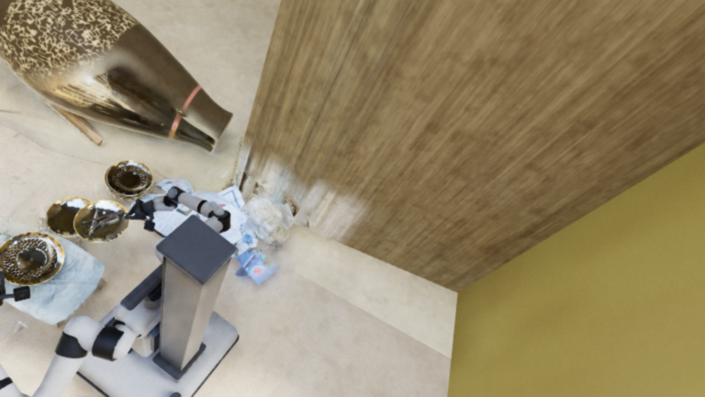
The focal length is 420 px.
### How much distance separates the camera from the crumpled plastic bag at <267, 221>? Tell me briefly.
I'd say 7.2 ft.

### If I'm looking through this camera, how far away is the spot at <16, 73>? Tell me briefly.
The depth is 6.6 ft.

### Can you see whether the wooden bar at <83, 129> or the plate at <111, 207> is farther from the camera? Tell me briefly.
The wooden bar is the farther one.

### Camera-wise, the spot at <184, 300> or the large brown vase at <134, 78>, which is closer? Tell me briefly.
Closer: the spot at <184, 300>

